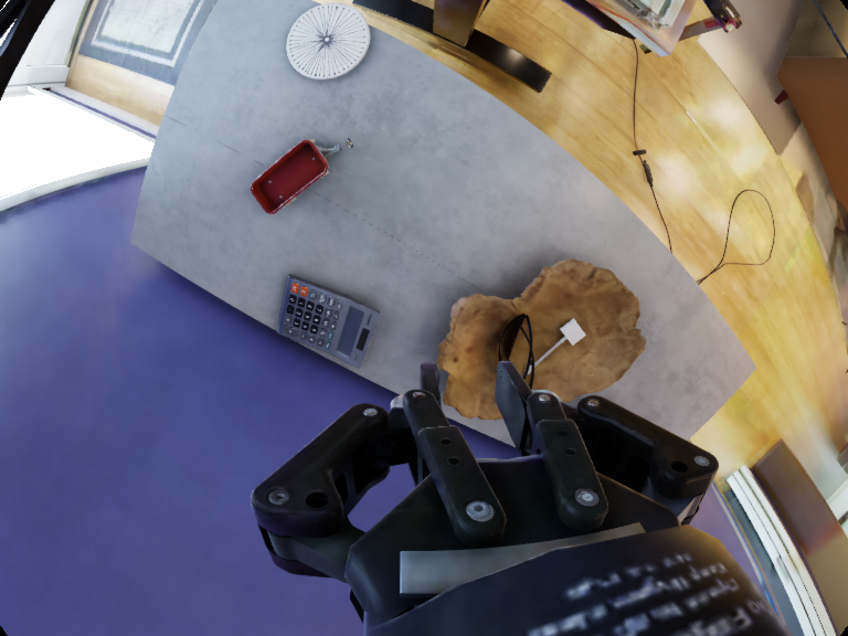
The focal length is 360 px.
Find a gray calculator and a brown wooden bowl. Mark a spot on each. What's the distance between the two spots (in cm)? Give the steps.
Gray calculator: at (336, 313), depth ≈ 49.3 cm
Brown wooden bowl: at (585, 298), depth ≈ 46.7 cm
Difference in the image plane ≈ 34.8 cm
Depth difference = 49.3 - 46.7 = 2.6 cm
Distance = √(difference in the image plane² + depth difference²) = √(34.8² + 2.6²) = 34.9 cm
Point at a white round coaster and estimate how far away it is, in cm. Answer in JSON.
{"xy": [337, 51], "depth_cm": 33.9}
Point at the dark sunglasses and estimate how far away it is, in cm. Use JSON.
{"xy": [508, 346], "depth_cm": 47.6}
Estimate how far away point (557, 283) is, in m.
0.45
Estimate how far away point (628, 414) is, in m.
0.11
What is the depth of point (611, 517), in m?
0.07
